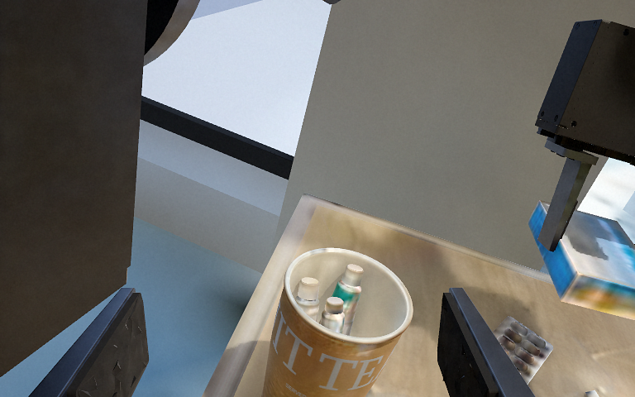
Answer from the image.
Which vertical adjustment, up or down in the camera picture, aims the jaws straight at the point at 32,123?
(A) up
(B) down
(A) up
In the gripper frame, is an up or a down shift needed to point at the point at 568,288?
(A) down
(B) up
(A) down
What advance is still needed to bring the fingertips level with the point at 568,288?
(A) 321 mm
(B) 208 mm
(B) 208 mm
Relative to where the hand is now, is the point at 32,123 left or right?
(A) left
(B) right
(A) left
